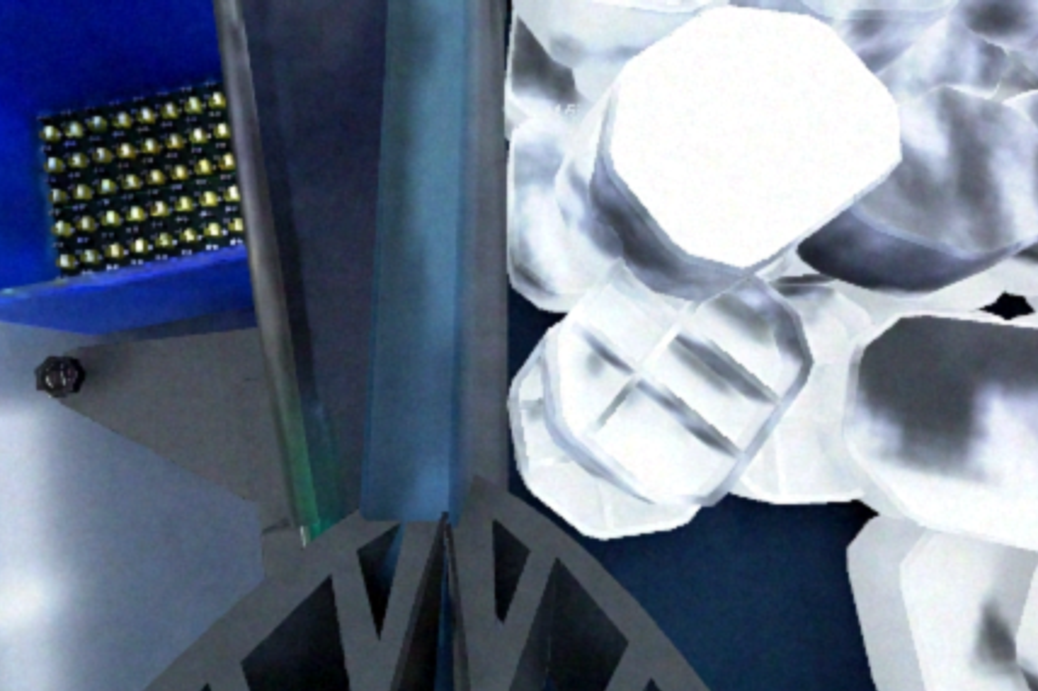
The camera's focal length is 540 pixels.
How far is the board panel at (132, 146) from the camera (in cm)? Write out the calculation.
Physical size ≈ 22.7 cm
Opposite edges: (44, 164), (189, 135)
Size in the image = √((189 − 44)² + (164 − 135)²) = 148 px
Depth = focal length × physical size / size in the image = 540 × 22.7 / 148 = 82.8 cm
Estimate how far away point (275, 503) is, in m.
0.825
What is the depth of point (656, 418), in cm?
9.6
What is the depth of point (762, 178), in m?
0.082
